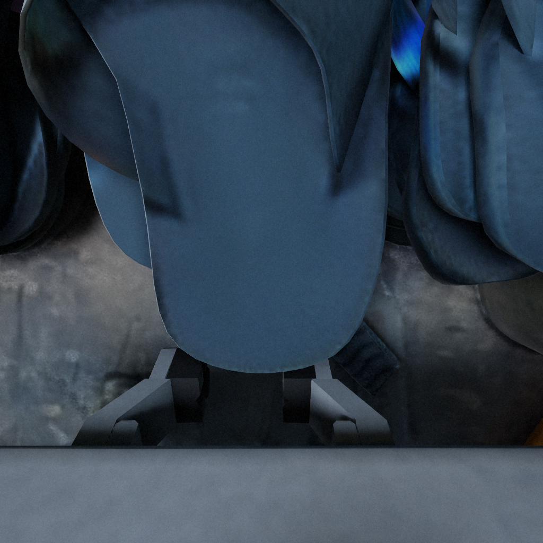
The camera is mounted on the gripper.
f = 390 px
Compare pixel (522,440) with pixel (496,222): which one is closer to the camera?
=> Of pixel (522,440) and pixel (496,222), nearest the camera position is pixel (496,222).
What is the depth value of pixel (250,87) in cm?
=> The distance between the lens and pixel (250,87) is 9.3 cm.
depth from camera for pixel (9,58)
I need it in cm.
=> Pixel (9,58) sits 14.7 cm from the camera.
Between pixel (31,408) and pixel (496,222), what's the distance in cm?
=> Pixel (31,408) and pixel (496,222) are 24.1 cm apart.
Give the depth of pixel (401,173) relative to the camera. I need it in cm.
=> The distance between the lens and pixel (401,173) is 13.9 cm.
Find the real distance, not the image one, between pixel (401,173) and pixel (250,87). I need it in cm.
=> The straight-line distance between pixel (401,173) and pixel (250,87) is 6.9 cm.
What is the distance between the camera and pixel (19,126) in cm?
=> Pixel (19,126) sits 15.2 cm from the camera.
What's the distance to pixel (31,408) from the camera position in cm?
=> The distance from the camera to pixel (31,408) comes out to 21.7 cm.
